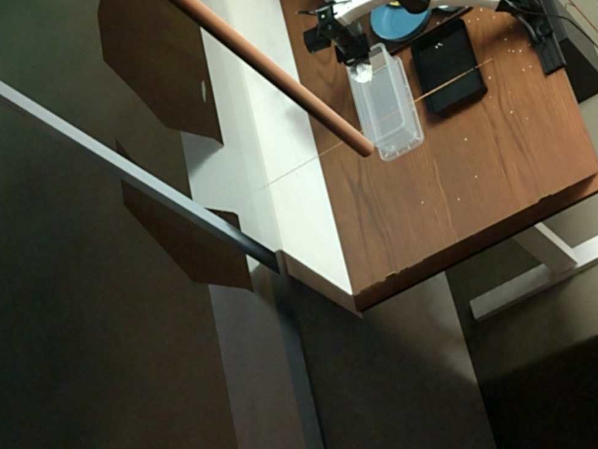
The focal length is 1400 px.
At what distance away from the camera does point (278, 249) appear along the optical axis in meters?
3.706

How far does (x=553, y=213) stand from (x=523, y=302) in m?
0.868

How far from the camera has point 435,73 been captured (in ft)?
13.454

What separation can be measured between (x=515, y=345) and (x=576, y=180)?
3.089 feet

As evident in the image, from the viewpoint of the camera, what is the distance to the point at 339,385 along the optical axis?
3634 millimetres

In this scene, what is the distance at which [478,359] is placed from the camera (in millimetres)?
4550

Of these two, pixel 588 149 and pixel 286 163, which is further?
pixel 286 163

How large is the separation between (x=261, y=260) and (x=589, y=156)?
2.987 ft

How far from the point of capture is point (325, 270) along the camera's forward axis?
3888 millimetres

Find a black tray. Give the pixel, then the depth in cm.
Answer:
(445,58), 410.0 cm

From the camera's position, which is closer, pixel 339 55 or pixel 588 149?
pixel 588 149

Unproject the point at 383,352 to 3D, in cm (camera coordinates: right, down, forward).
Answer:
(24.0, 36.4, 398.1)

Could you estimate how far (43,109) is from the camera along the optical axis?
304.3 cm

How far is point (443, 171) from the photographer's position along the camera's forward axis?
12.979 feet

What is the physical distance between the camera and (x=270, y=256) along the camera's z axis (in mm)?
3674

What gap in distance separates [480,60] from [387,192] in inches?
18.21

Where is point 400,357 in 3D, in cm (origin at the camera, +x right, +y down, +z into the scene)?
(29.5, 38.6, 407.2)

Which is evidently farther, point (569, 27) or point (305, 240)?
point (569, 27)
